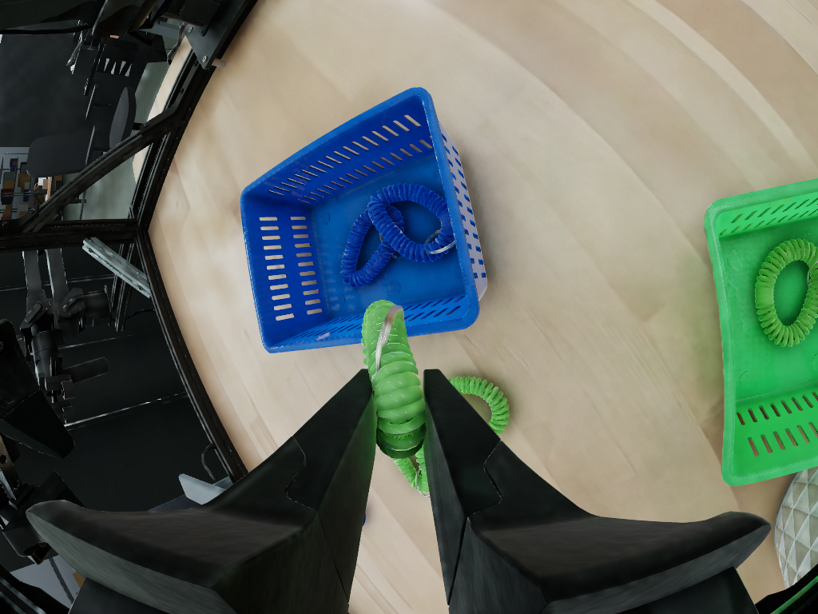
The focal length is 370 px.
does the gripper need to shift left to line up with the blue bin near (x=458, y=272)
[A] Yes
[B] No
B
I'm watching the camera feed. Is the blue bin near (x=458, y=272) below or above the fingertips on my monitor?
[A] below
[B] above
B
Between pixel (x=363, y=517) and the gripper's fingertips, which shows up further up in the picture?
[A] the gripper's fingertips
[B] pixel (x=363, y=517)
A
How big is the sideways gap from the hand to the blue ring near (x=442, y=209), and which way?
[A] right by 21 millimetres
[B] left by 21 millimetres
A
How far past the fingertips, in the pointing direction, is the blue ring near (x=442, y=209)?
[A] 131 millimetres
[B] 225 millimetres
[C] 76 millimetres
A
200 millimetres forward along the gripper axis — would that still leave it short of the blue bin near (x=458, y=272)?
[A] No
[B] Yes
A
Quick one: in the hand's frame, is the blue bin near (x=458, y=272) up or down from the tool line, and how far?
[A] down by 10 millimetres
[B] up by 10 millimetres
A
